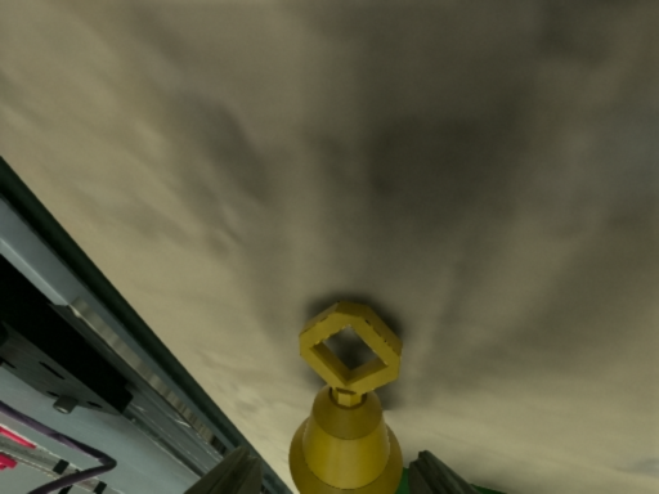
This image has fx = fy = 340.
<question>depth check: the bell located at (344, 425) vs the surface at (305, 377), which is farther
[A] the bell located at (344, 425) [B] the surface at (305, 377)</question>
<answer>[B] the surface at (305, 377)</answer>
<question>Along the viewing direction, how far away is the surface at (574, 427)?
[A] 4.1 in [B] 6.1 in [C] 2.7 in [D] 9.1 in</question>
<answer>[A] 4.1 in</answer>
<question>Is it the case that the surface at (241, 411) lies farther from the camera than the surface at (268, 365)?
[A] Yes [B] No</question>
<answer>[A] Yes</answer>
